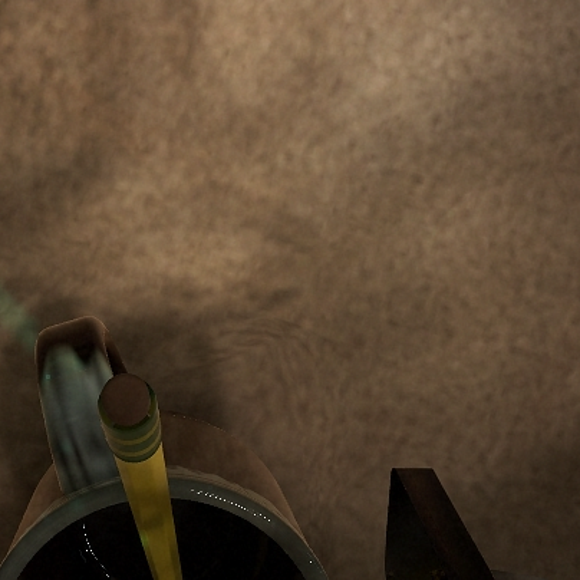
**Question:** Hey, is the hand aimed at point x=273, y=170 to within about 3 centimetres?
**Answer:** nope

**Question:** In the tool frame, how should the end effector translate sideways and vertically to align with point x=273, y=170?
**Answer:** Right 3.5 centimetres / up 3.6 centimetres.

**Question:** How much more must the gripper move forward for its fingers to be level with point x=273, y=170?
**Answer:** About 11.1 centimetres.

